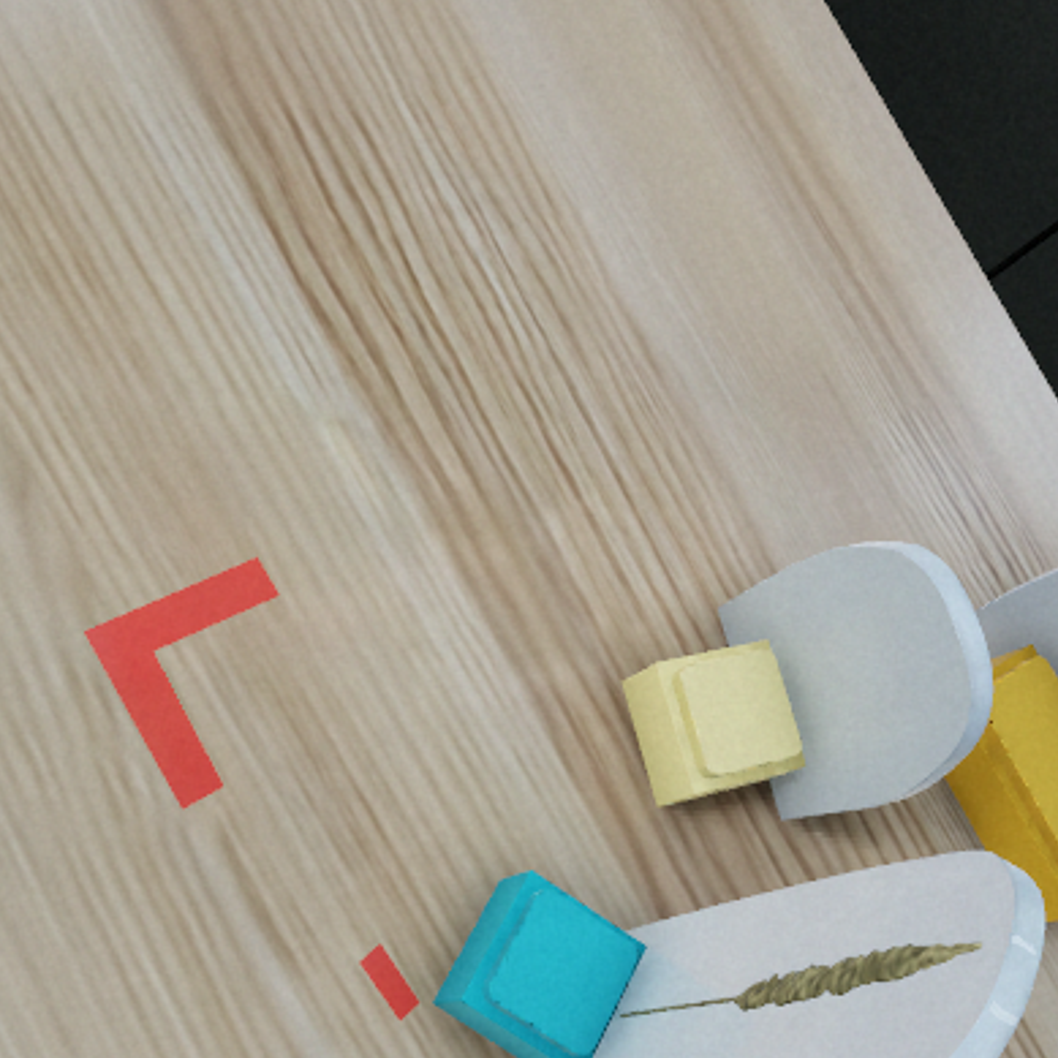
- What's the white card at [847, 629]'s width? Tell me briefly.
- The white card at [847, 629] is roughly 58 mm across.
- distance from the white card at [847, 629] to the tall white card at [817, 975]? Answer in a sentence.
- The segment joining the white card at [847, 629] and the tall white card at [817, 975] has a length of 103 mm.
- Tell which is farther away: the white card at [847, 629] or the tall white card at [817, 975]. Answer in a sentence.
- Of the white card at [847, 629] and the tall white card at [817, 975], the more distant from the viewpoint is the white card.
